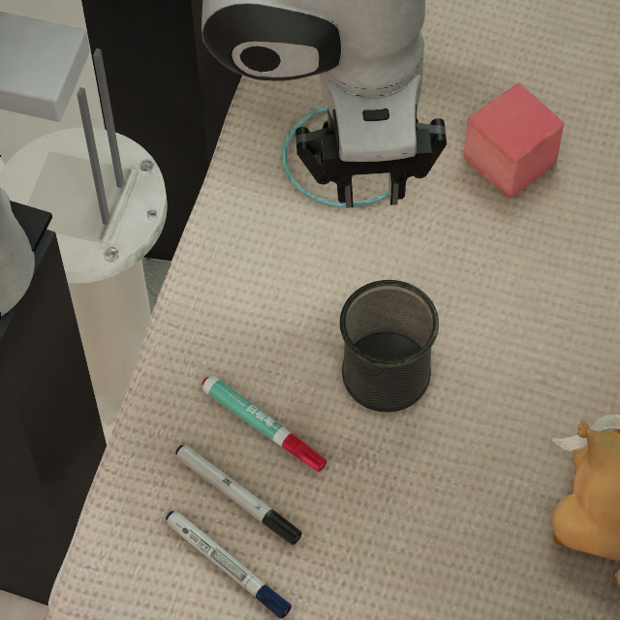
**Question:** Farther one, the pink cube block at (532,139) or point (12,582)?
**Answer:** point (12,582)

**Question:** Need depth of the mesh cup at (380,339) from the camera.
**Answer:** 1.80 metres

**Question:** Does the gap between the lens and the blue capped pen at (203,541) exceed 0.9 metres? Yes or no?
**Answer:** yes

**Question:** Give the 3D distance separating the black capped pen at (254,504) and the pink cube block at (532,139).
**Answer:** 0.46 metres

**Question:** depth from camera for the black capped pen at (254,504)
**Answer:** 1.70 metres

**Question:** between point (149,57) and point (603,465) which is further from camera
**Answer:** point (149,57)

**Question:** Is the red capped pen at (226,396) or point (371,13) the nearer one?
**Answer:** point (371,13)

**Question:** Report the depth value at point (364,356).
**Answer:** 1.68 metres

